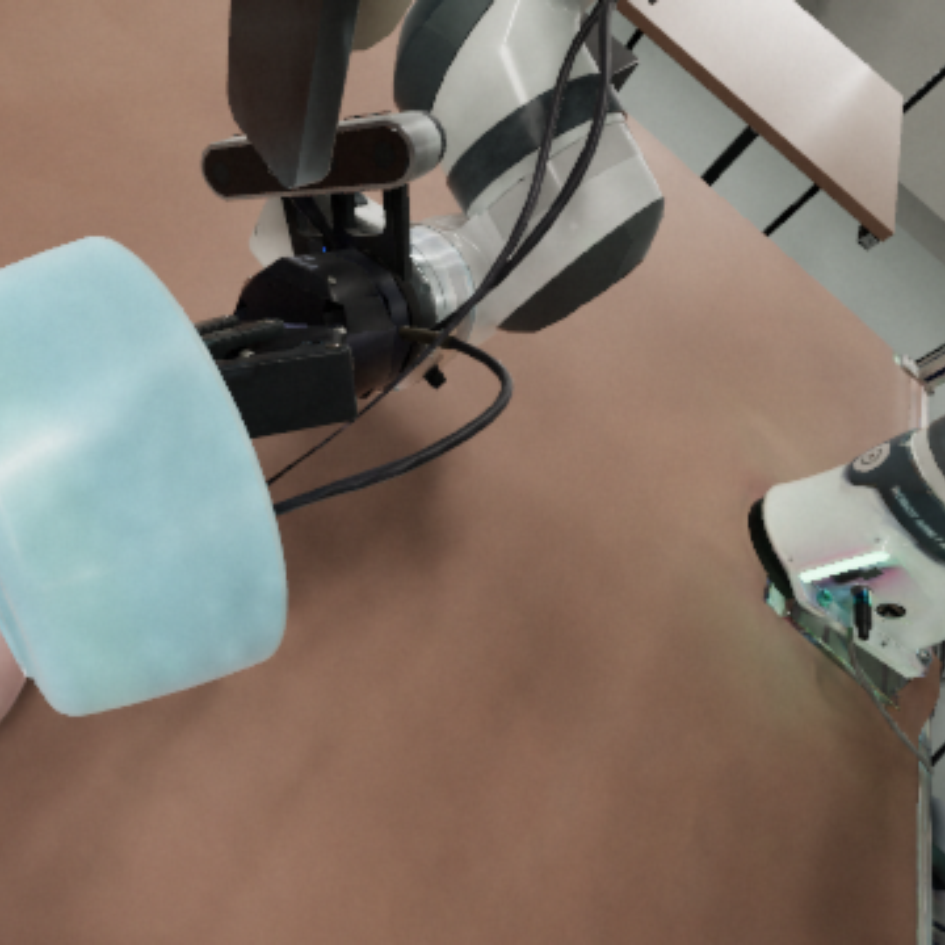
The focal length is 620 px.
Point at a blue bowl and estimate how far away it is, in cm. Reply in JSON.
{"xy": [179, 552], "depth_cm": 11.9}
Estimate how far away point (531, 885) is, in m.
0.39
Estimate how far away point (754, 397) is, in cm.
80.8
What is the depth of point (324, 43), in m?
0.08
